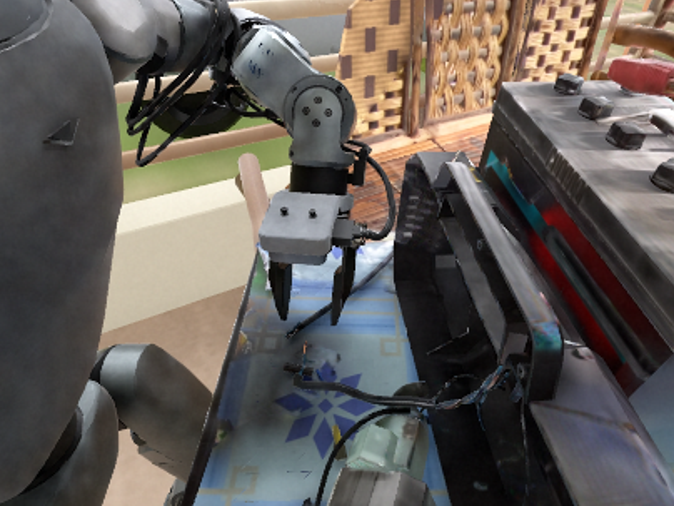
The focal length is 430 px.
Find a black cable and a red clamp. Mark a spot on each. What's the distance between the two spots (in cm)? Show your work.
Black cable: at (372, 398), depth: about 31.5 cm
Red clamp: at (636, 75), depth: about 32.3 cm
Gap across the image: about 30.9 cm
Depth gap = 32.3 - 31.5 = 0.8 cm
Straight-line distance = sqrt(gap across the image^2 + depth gap^2) = sqrt(30.9^2 + 0.8^2) = 30.9 cm
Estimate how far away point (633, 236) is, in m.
0.234
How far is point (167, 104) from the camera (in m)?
0.390
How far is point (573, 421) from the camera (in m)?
0.198
